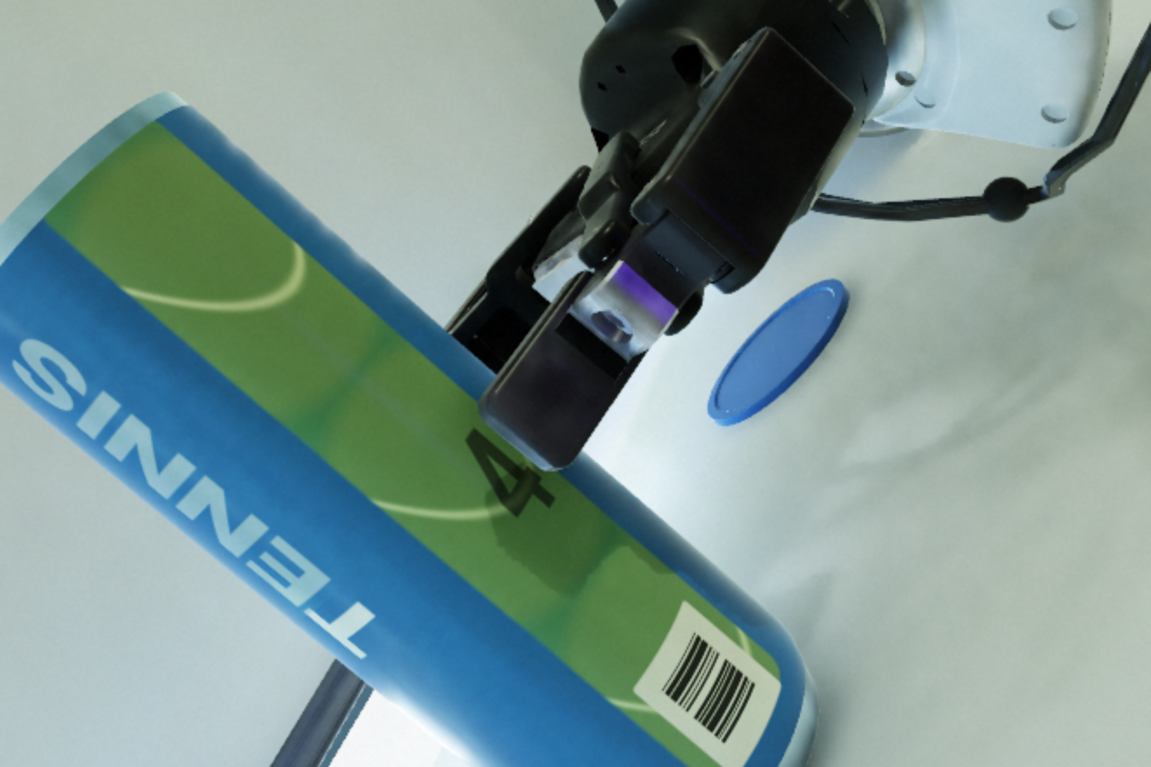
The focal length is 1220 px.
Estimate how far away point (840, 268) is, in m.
0.51
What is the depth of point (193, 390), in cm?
24.2
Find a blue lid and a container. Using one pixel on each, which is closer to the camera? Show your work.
Blue lid: pixel (823, 310), depth ≈ 48.0 cm
Container: pixel (207, 319), depth ≈ 24.3 cm
Comparison: 24.3 < 48.0
Closer: container
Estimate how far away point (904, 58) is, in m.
0.34
